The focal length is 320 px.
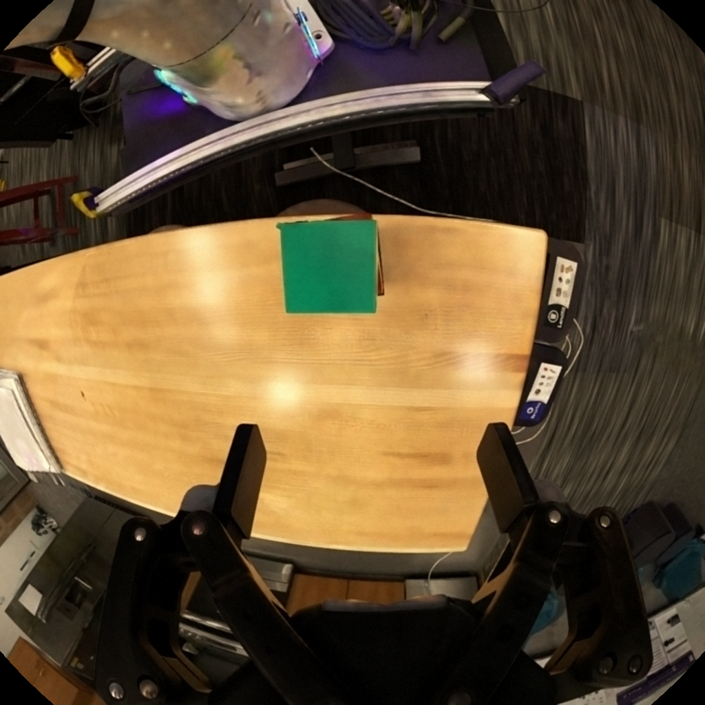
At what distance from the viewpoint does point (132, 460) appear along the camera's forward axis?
0.53 metres

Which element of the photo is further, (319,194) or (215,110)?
(319,194)

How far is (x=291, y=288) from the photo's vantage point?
5.84 inches

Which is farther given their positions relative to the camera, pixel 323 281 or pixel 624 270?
pixel 624 270

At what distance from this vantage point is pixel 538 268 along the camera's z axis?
12.80 inches

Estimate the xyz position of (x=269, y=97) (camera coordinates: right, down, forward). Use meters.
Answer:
(-0.085, -0.260, 0.244)

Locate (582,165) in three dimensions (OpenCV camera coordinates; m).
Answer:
(1.048, -0.851, 1.003)

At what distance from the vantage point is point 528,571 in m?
0.06

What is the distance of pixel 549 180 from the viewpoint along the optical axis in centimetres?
106.6

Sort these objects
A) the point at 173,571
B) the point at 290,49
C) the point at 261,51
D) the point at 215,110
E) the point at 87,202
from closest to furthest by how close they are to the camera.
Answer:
1. the point at 173,571
2. the point at 261,51
3. the point at 290,49
4. the point at 215,110
5. the point at 87,202

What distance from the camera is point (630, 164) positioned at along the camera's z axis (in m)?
0.94

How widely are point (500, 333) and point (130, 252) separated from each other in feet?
1.69

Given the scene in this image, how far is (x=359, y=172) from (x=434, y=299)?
1057 mm

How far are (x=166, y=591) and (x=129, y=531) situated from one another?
25 millimetres

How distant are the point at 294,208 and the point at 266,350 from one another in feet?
1.20

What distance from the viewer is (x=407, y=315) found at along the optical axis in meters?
0.36

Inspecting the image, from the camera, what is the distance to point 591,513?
0.07 m

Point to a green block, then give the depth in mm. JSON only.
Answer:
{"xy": [345, 261], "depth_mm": 141}
